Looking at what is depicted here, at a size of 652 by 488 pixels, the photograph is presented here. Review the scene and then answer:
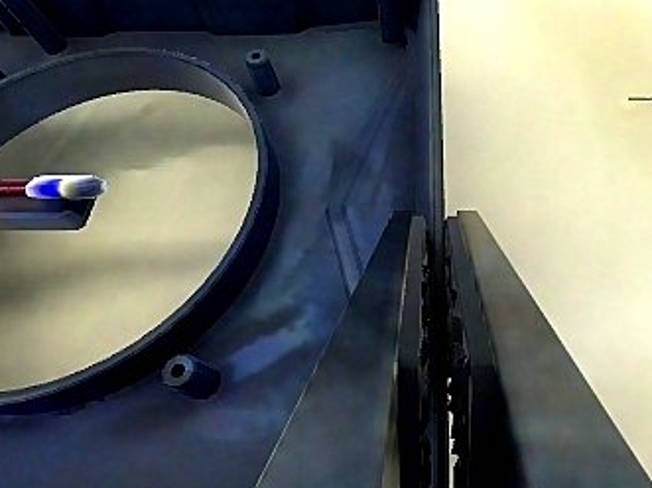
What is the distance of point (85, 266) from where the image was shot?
0.179 meters

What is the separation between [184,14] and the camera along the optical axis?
0.167 m

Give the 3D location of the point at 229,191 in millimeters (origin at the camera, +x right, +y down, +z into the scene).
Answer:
(-31, -21, 182)

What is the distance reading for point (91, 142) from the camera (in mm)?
208

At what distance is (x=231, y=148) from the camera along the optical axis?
192 millimetres

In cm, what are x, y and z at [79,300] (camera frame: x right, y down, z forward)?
(-7.8, 1.8, 17.3)

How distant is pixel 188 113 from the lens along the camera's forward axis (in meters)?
0.206

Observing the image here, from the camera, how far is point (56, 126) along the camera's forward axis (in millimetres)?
217

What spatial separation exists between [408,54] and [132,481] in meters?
0.133

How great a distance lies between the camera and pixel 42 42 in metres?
0.172

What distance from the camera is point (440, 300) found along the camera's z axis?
0.075 m

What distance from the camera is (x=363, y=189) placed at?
122mm

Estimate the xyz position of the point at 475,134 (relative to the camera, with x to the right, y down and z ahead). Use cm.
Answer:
(6.3, -4.4, 17.0)
